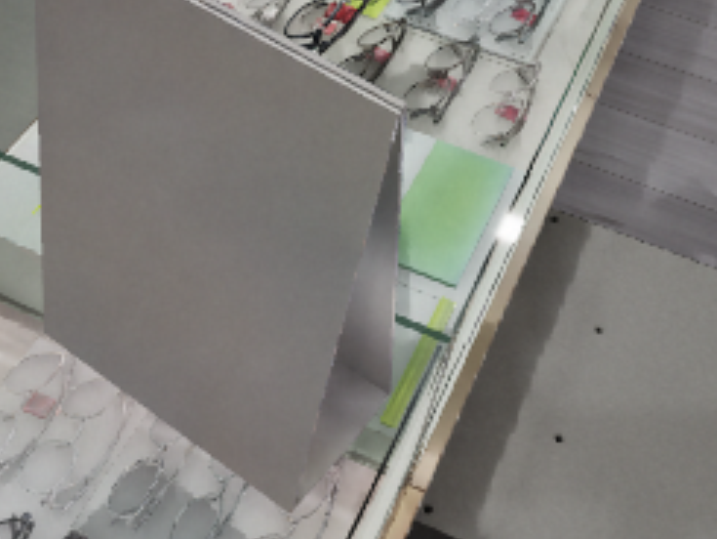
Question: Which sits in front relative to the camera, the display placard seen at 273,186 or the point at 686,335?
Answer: The display placard seen at 273,186 is closest.

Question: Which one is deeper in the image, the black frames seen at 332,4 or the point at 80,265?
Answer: The farther one is the black frames seen at 332,4.

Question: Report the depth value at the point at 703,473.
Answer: 1282mm or so.

